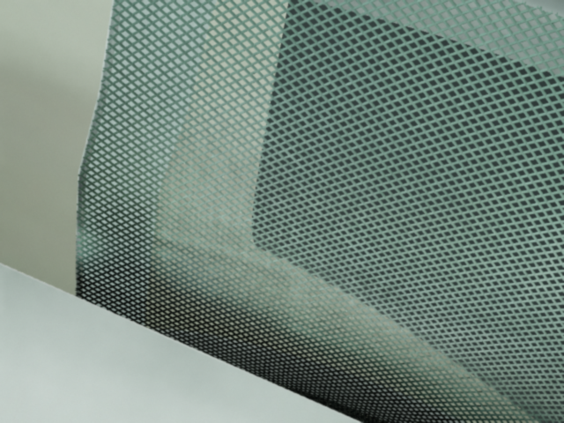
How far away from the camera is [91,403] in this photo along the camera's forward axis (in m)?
0.633

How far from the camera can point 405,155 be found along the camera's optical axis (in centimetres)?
53.3

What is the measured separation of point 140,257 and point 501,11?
28.3 centimetres

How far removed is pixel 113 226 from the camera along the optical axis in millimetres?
638

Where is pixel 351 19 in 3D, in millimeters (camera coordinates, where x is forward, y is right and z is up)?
(482, 29, 81)

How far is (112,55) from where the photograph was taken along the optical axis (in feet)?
1.747

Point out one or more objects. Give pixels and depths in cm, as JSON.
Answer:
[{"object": "chair", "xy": [455, 228], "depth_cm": 55.9}]

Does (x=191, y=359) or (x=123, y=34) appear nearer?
(x=123, y=34)

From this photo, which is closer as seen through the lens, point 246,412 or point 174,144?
point 174,144

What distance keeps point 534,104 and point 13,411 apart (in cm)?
32.6

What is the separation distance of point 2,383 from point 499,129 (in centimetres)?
30.5

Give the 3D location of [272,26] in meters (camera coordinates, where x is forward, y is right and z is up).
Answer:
(0.497, -0.004, 0.080)

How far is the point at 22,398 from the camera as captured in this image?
25.02 inches

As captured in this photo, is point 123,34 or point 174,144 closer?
point 123,34

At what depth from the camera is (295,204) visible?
0.584 metres

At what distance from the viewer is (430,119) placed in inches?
24.17

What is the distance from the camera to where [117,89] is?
0.549 metres

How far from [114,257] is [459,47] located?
9.21 inches
